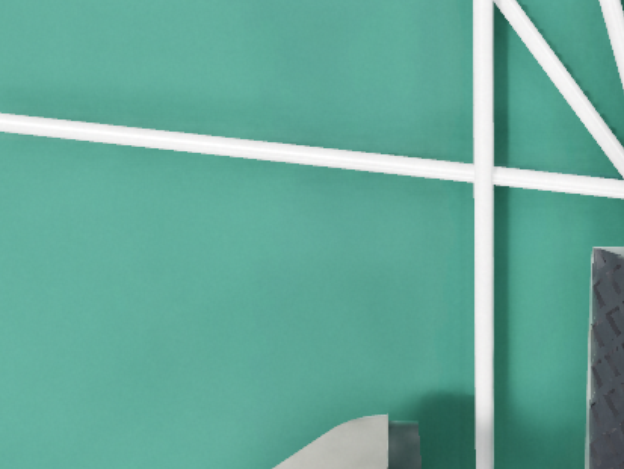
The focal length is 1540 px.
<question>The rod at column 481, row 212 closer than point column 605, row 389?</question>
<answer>No</answer>
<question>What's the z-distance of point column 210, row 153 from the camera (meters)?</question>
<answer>Approximately 0.132 meters</answer>
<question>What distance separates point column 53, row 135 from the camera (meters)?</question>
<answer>Approximately 0.133 meters</answer>
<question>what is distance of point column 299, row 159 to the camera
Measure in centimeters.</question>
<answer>Approximately 13.0 centimeters</answer>
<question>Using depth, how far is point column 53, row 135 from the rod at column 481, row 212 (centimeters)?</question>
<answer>Approximately 3.7 centimeters</answer>
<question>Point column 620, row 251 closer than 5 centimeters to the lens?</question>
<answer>No</answer>
